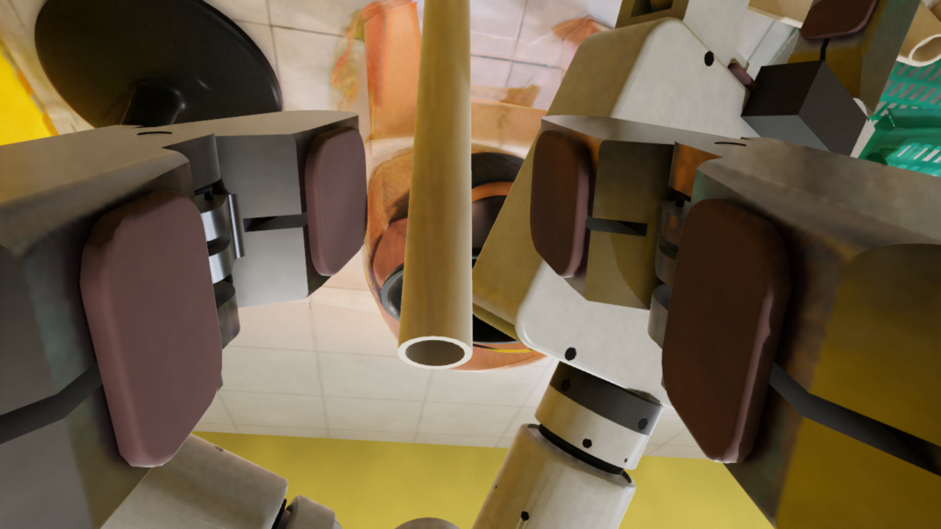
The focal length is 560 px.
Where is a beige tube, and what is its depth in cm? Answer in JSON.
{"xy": [448, 330], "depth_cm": 12.2}
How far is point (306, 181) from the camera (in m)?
0.108
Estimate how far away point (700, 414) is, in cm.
7.0
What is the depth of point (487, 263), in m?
0.213
